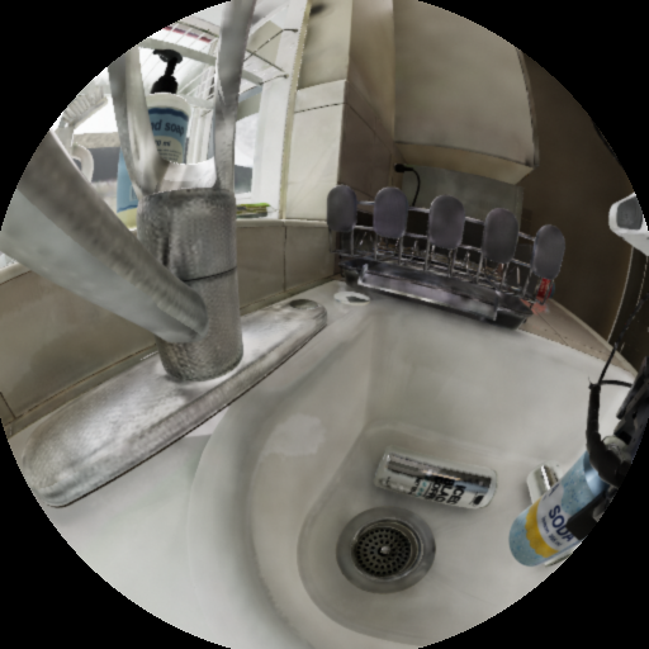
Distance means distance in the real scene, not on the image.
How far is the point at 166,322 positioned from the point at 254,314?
11.5 centimetres

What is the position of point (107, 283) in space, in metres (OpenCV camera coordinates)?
(-0.044, -0.008, 0.032)

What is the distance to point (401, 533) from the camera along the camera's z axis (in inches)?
7.70

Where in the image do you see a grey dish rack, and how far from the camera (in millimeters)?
[389, 205], 221 millimeters

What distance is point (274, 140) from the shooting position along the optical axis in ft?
1.08

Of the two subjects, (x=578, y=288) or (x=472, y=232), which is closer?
(x=472, y=232)

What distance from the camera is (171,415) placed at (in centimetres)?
8.0

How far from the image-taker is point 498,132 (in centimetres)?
33.5

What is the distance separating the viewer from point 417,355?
0.29m

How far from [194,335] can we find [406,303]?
25.5cm

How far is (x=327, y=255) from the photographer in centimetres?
34.9

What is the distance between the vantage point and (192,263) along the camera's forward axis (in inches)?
3.14

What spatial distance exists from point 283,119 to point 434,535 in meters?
0.67

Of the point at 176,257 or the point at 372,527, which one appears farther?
the point at 372,527

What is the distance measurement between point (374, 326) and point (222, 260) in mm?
201

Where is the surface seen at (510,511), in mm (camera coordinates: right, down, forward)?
(257, 259, 171)

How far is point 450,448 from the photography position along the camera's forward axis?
0.29 m

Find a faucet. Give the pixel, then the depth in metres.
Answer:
(138, 406), 0.077 metres

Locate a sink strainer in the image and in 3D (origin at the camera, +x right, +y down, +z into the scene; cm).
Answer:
(388, 560), at (7.4, 27.5, 16.2)

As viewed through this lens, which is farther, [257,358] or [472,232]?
[472,232]

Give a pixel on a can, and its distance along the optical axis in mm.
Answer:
(411, 469), 217 mm
